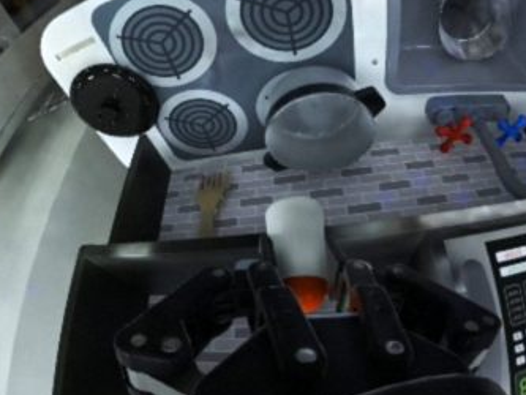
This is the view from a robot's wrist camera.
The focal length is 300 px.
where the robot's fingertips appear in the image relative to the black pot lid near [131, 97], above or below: below
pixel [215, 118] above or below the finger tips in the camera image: above
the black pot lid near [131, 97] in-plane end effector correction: left 161 millimetres, up 100 millimetres
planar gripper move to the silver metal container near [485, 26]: right 303 millimetres, up 230 millimetres
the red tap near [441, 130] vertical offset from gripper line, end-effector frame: up 72 millimetres
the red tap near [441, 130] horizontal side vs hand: right
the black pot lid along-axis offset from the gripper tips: 189 millimetres
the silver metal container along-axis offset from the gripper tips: 173 millimetres
